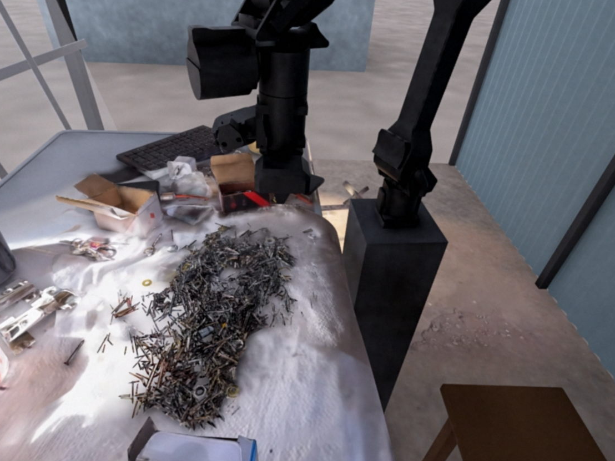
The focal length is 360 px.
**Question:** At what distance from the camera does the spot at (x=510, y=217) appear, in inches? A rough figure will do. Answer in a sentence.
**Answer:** In this image, the depth of the spot at (x=510, y=217) is roughly 83 in.

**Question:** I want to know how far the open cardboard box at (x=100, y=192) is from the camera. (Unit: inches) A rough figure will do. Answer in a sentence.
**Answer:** From the viewpoint of this photo, the open cardboard box at (x=100, y=192) is 22 in away.

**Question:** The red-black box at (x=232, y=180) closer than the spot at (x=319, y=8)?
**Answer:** no

